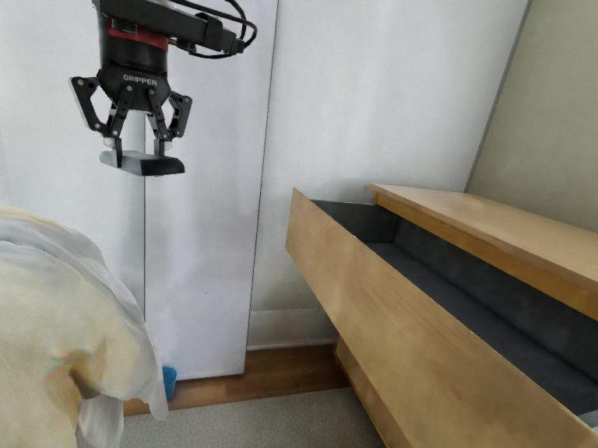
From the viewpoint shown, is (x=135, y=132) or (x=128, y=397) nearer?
(x=128, y=397)

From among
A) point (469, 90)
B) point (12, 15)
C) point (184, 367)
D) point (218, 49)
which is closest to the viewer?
point (218, 49)

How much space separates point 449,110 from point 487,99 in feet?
0.564

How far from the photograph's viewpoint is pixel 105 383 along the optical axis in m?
0.389

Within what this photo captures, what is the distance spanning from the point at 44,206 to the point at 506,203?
1557 mm

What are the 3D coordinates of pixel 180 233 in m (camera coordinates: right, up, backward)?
(-0.371, -0.030, -0.922)

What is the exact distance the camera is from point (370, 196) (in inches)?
45.93

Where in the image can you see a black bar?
[129, 163]

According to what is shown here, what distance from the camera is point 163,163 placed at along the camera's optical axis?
34.1cm

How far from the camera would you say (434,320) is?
15.04 inches

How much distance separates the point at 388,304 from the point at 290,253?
0.494 meters

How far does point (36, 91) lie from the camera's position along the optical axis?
0.780 m

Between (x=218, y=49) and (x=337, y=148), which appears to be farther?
(x=337, y=148)

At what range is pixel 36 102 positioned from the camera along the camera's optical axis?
0.789m

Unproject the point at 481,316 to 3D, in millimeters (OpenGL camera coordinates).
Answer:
(431, -219, -696)

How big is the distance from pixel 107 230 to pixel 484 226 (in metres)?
1.079

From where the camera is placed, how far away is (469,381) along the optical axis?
33.2 centimetres

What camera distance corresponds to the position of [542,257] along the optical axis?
51.5 centimetres
